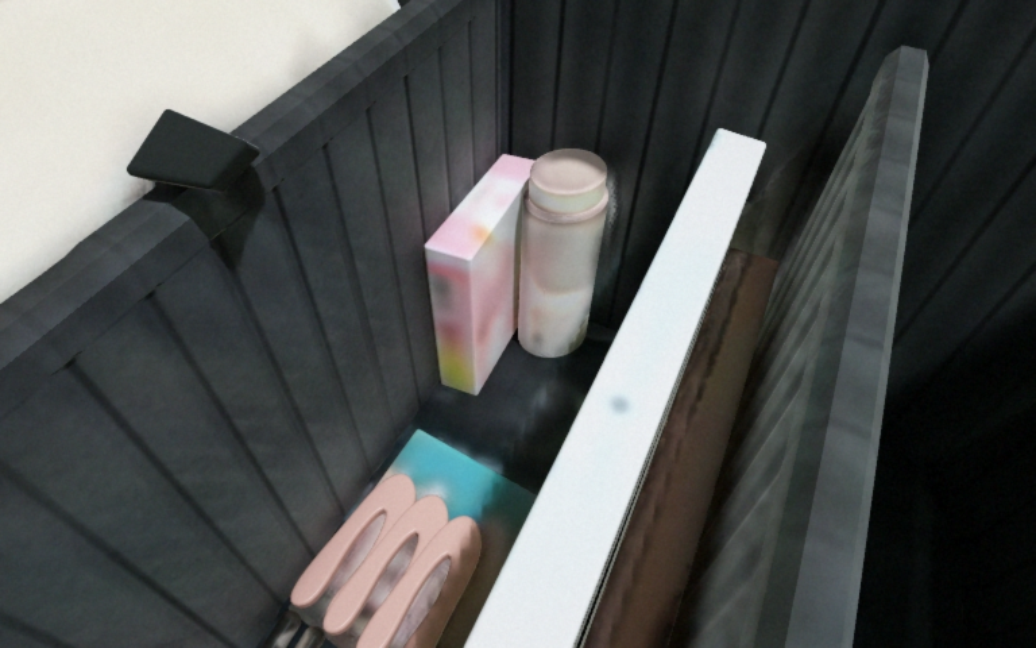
> What's the camera's distance to the brown rectangular panel @ (706, 381)?
13.9 cm
> To pick up the beige cosmetic container, how wide is it across?
2.6 cm
> Quick check: how far is the brown rectangular panel @ (706, 381) from the beige cosmetic container @ (567, 243)?
7.8 cm
> Hey, which is nearer the camera, the beige cosmetic container or the slim palette @ (571, 550)?
the slim palette
